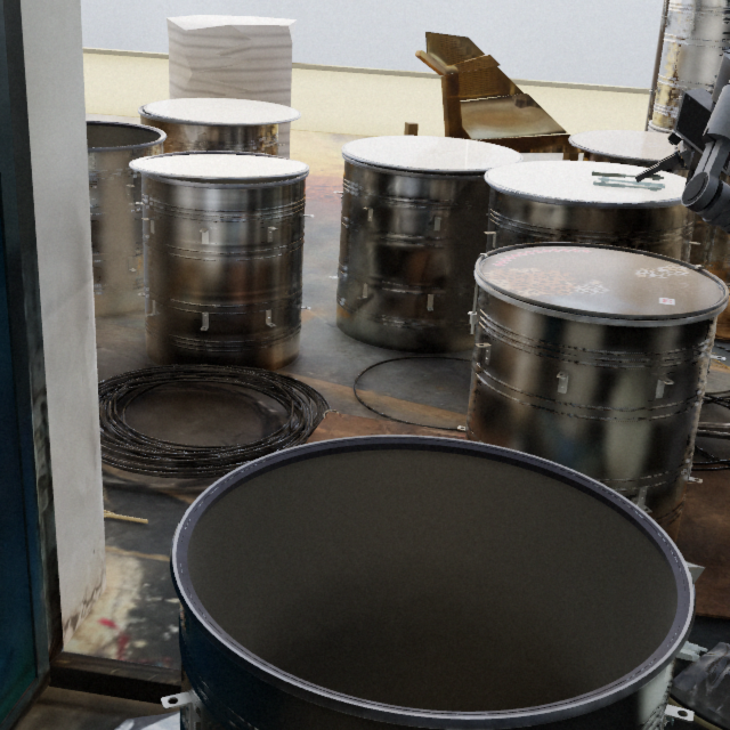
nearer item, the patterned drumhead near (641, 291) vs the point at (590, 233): The patterned drumhead near (641, 291)
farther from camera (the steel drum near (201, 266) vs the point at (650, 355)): The steel drum near (201, 266)
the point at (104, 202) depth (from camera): 2.74 m
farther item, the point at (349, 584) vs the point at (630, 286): The point at (630, 286)
